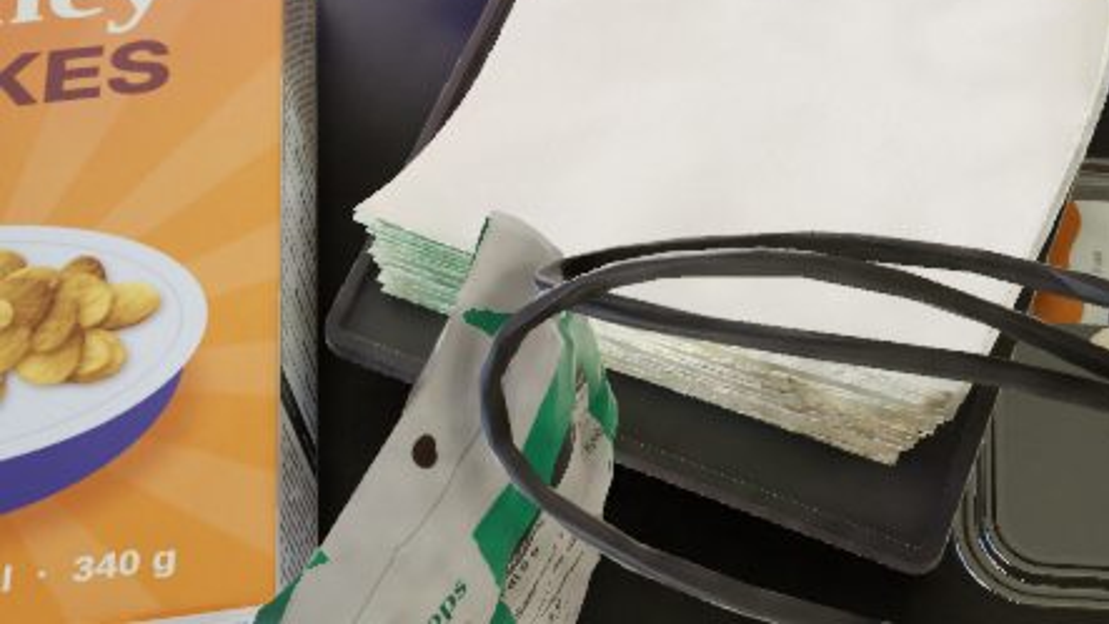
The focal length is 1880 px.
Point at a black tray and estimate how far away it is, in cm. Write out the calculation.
Pixel: (787, 482)
Opposite edges: (623, 465), (968, 479)
Apparent size = sqrt((968 - 623)^2 + (479 - 465)^2) = 345 px
Real size: about 10.4 cm
Depth = focal length * real size / apparent size = 1880 * 10.4 / 345 = 56.7 cm
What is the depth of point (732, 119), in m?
0.582
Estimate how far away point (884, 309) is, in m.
0.543
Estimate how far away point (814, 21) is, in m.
0.607
